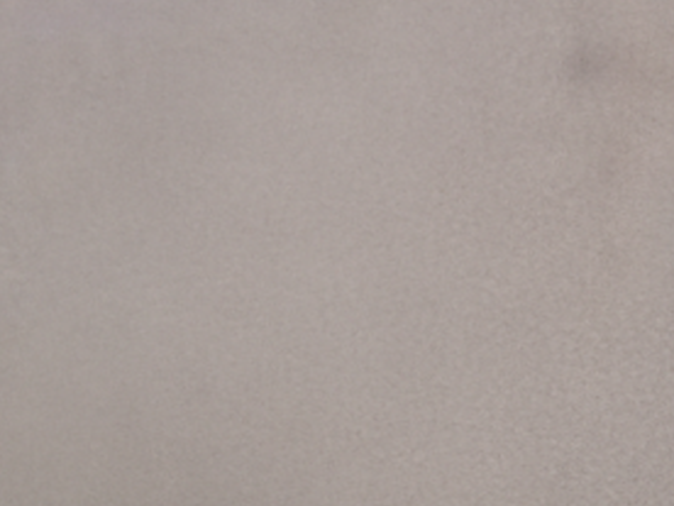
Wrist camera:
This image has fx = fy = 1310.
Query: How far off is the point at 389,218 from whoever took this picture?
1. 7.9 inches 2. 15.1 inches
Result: 1
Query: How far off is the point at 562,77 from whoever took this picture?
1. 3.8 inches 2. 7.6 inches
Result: 2
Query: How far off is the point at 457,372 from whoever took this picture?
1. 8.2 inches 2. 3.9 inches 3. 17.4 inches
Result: 1
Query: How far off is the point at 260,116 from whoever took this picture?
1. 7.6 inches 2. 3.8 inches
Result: 1
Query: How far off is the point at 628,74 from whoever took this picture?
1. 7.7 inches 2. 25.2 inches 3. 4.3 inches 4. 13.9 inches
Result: 1
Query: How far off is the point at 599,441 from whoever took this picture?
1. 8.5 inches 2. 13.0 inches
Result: 1
